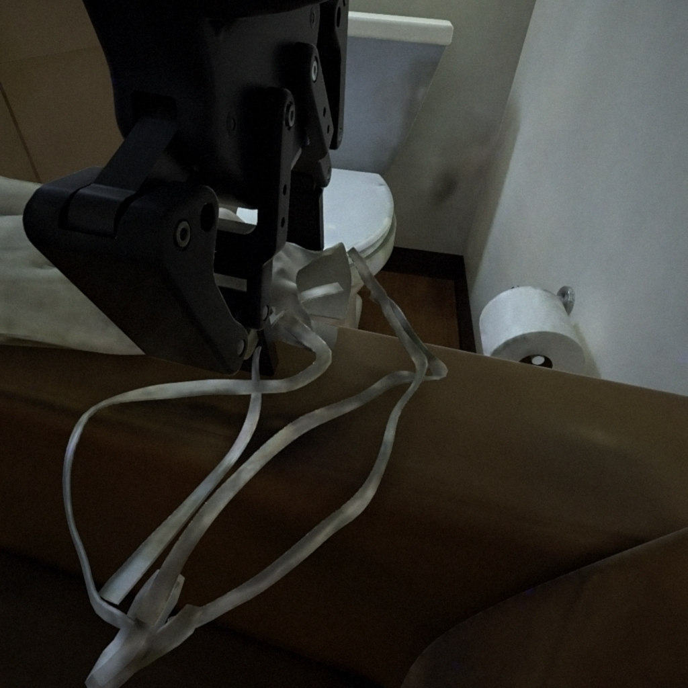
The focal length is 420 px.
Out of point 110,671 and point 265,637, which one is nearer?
point 110,671

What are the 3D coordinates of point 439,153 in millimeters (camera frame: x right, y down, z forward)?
(309, -620, 1359)

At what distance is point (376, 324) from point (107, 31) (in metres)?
1.324

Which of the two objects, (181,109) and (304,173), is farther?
(304,173)

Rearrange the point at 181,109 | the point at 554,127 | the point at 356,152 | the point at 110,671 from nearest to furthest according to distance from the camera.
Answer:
the point at 181,109 < the point at 110,671 < the point at 554,127 < the point at 356,152

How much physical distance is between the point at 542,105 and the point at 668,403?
92.3cm

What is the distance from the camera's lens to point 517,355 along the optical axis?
53.7cm

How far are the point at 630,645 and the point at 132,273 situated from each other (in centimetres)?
15.9

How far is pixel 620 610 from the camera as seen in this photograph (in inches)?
4.96

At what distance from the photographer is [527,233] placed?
87.7 cm

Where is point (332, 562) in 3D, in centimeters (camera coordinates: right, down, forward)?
(-0.6, 11.2, 21.3)

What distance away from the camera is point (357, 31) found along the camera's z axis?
0.996 meters

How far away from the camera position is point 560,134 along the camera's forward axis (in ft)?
2.533

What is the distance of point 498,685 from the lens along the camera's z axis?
0.151 metres

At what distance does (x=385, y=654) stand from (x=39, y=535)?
0.876 ft

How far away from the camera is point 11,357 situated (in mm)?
198

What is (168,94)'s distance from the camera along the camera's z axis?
81 millimetres

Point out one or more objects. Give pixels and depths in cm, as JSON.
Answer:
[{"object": "cream drawstring bag", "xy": [294, 283], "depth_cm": 16.1}]
